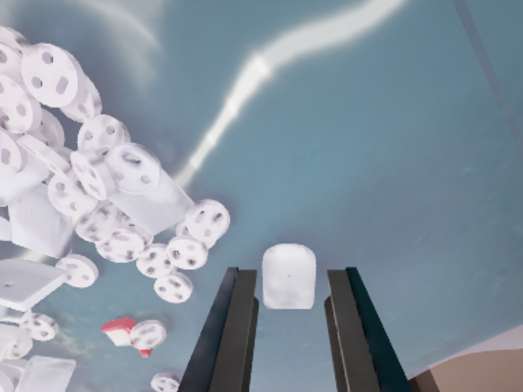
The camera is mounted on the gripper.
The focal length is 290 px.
Q: Confirm or deny: the white holed disc seen at (45,72) is wider than 50mm. (yes/no)
A: no
Q: How far away does the white holed disc seen at (45,72) sit from the point where this was shot? (in mm)
A: 88mm
Q: Guess how far the white cover seen at (300,293) is from the lens. (in mm)
A: 125mm
Q: Let's figure out how wide the white cover seen at (300,293) is. (in mm)
A: 22mm
Q: Estimate the real-world distance between the white cover seen at (300,293) and the white holed disc seen at (45,72). (in mm)
A: 115mm
